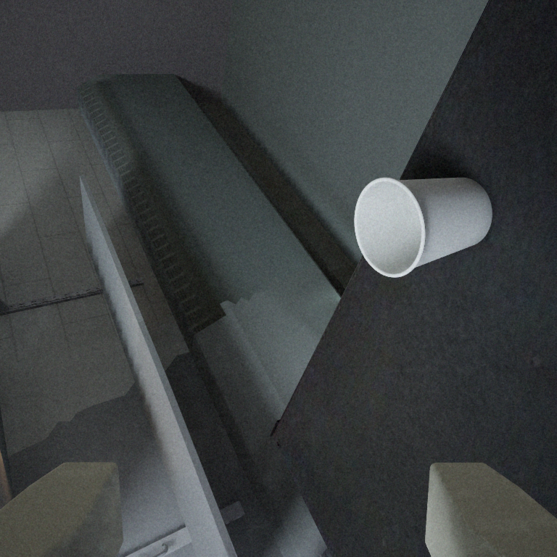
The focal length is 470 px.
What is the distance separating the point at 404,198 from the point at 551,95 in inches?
5.35

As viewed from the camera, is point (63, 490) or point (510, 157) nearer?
point (63, 490)

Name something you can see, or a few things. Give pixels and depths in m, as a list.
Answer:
- white paper cup [401, 223]: 0.437 m

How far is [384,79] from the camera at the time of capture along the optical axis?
1.516 meters

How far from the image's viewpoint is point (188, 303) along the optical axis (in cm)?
141.7

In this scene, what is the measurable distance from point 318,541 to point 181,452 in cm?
36.0

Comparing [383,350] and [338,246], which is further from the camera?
[338,246]

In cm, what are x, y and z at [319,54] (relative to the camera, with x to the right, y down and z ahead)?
(15.7, -85.8, 177.8)

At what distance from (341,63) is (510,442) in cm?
155.8

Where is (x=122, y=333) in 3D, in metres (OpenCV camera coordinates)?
(-0.452, 0.158, 1.344)

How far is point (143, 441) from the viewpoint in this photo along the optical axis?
1.217 m

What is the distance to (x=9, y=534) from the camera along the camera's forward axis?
9.4 centimetres

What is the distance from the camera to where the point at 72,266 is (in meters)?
1.578

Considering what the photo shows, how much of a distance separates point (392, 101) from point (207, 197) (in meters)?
0.722

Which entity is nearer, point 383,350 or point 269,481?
point 383,350

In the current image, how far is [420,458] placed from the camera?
551mm

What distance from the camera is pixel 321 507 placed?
80.9cm

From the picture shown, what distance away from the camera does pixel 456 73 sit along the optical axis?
0.401 meters
